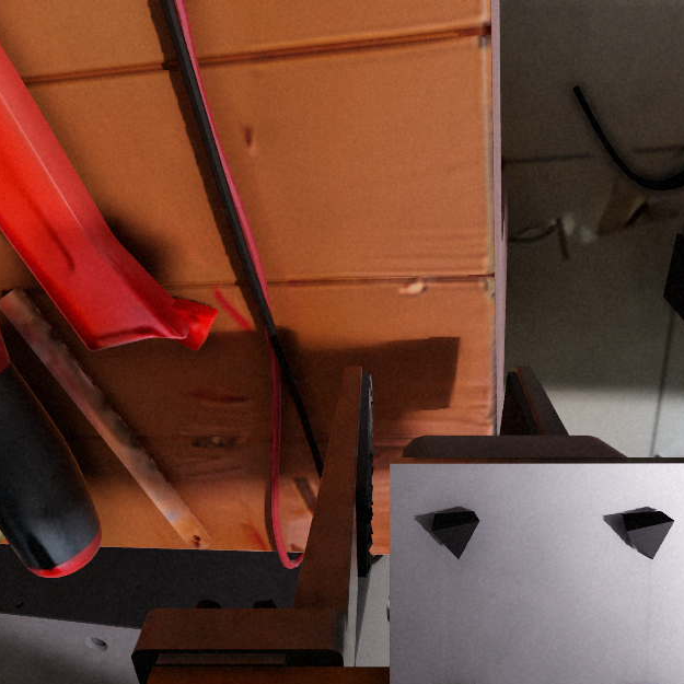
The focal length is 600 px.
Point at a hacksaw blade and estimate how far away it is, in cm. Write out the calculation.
Position in the image: (100, 409)
Endpoints: (7, 294), (207, 546)
Apparent size = √((207 - 7)² + (546 - 294)²) = 322 px
True size ≈ 11.5 cm
Distance = focal length · true size / apparent size = 600 · 11.5 / 322 = 21.4 cm
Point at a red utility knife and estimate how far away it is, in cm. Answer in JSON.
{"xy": [61, 228], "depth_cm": 15.6}
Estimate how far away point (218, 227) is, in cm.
16.3
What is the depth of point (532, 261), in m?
0.529
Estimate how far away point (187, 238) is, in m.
0.166
